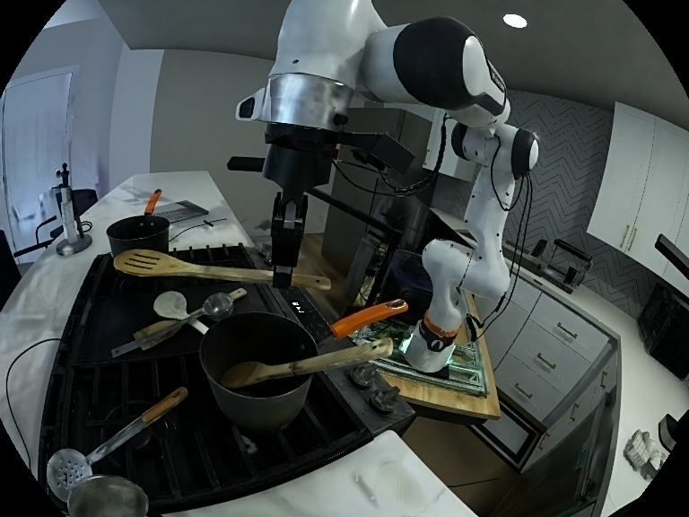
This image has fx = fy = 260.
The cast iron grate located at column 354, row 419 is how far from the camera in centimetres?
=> 36.5
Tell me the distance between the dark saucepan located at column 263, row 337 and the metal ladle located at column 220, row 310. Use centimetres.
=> 18.5
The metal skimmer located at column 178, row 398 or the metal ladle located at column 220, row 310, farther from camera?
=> metal ladle
